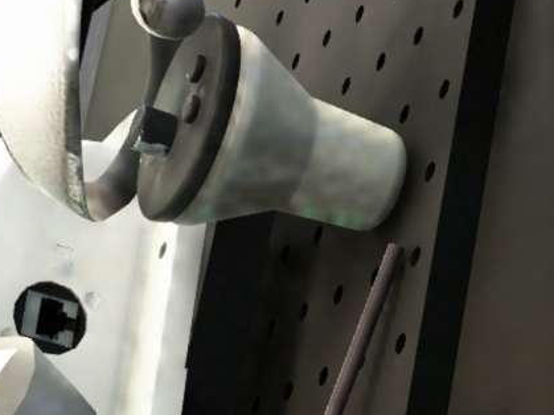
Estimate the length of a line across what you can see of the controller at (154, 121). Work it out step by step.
Actual size ~ 7.2 cm
Edges: (67, 207), (249, 30)
Size in the image = sqrt((249 - 67)**2 + (207 - 30)**2) = 254 px
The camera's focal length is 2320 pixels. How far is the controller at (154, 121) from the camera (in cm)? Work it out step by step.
Distance = focal length * actual size / size in the image = 2320 * 7.2 / 254 = 65.8 cm
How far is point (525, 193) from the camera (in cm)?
61.2
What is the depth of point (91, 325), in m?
0.709
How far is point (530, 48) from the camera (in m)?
0.637
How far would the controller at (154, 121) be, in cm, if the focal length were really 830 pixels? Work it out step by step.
Distance = focal length * actual size / size in the image = 830 * 7.2 / 254 = 23.5 cm
